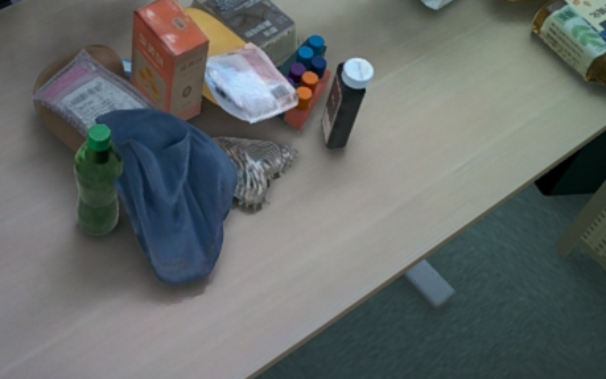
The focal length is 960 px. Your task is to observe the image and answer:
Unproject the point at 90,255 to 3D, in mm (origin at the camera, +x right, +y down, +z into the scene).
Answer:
(-281, 88, 1264)

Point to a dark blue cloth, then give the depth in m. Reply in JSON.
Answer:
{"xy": [194, 180], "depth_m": 1.273}

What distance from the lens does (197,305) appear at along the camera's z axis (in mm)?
1252

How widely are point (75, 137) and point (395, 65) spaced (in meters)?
0.54

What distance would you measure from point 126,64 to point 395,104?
0.42 meters

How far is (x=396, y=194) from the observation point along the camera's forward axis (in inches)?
55.23

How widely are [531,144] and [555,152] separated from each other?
0.04 metres

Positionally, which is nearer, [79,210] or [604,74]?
[79,210]

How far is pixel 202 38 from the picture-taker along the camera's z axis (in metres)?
1.28

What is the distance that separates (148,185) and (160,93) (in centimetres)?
17.9

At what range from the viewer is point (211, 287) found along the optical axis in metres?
1.27

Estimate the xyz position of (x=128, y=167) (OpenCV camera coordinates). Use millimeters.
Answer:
(-220, -28, 1209)

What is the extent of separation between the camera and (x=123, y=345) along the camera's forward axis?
1205 millimetres

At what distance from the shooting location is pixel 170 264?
1.23 m

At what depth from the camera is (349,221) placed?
1.36 metres

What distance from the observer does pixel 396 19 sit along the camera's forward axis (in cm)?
159.5

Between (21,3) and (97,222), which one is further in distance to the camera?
(21,3)

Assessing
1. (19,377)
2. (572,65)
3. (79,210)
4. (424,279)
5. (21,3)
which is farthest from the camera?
(424,279)
